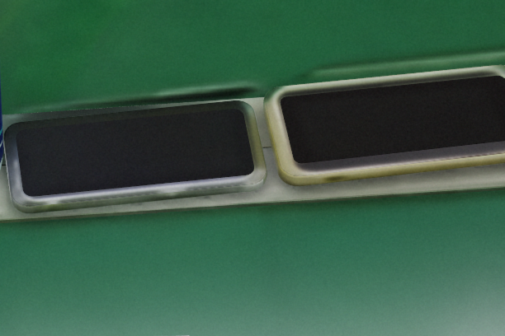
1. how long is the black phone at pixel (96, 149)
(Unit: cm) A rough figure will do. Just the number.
16
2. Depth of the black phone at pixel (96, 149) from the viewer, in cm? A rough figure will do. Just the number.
152
